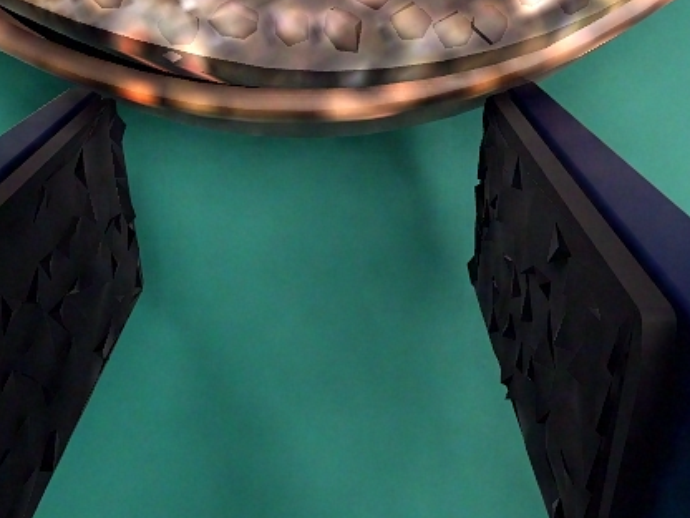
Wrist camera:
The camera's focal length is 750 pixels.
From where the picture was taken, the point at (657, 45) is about 119mm away.
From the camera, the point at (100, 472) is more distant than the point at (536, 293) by 56mm.
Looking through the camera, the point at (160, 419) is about 121mm away.
